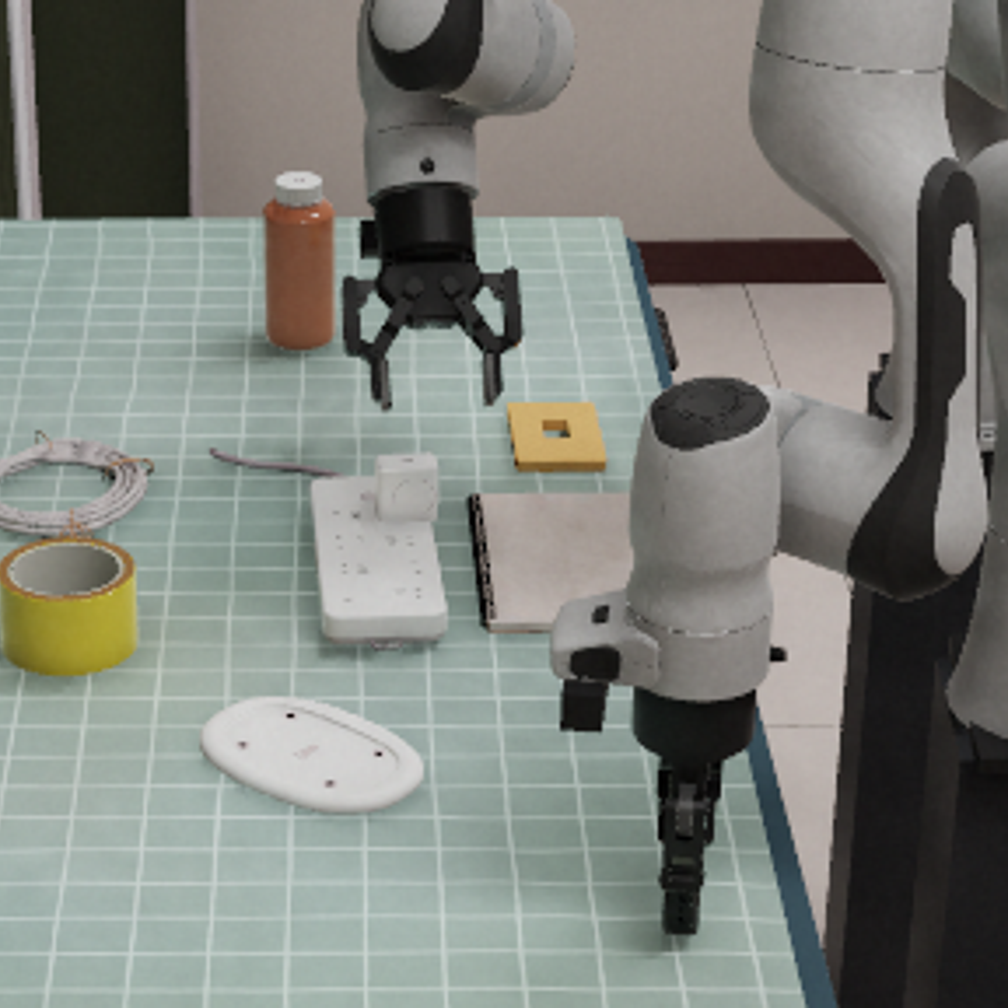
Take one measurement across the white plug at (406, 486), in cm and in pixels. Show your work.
Real size ≈ 5.1 cm
Opposite edges: (406, 455), (406, 521)
Size in the image = 521 − 455 = 66 px
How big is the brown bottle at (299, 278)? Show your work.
Real size ≈ 12.7 cm
Opposite edges: (299, 207), (299, 349)
Size in the image = 349 − 207 = 142 px
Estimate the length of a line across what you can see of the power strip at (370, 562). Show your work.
Real size ≈ 9.3 cm
Opposite edges: (315, 568), (437, 555)
Size in the image = √((437 − 315)² + (568 − 555)²) = 123 px
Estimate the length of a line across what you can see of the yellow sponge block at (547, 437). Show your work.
Real size ≈ 7.3 cm
Opposite edges: (511, 437), (602, 437)
Size in the image = 602 − 511 = 91 px
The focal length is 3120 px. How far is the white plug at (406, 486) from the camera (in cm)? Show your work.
Depth = focal length × real size ÷ size in the image = 3120 × 5.1 ÷ 66 = 241.1 cm
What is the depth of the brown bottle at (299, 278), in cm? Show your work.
Depth = focal length × real size ÷ size in the image = 3120 × 12.7 ÷ 142 = 279.0 cm
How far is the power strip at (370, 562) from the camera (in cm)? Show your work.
Depth = focal length × real size ÷ size in the image = 3120 × 9.3 ÷ 123 = 235.9 cm
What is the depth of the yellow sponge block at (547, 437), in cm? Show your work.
Depth = focal length × real size ÷ size in the image = 3120 × 7.3 ÷ 91 = 250.3 cm
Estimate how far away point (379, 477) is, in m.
2.351
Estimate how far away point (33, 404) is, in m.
2.628
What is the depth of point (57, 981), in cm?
188.7
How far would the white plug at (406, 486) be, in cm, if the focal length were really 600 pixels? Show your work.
Depth = focal length × real size ÷ size in the image = 600 × 5.1 ÷ 66 = 46.4 cm
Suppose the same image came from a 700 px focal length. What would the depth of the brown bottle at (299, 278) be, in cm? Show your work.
Depth = focal length × real size ÷ size in the image = 700 × 12.7 ÷ 142 = 62.6 cm
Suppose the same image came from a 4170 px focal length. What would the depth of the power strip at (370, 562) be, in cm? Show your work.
Depth = focal length × real size ÷ size in the image = 4170 × 9.3 ÷ 123 = 315.3 cm
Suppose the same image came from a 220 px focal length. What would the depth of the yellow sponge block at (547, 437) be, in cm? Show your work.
Depth = focal length × real size ÷ size in the image = 220 × 7.3 ÷ 91 = 17.6 cm
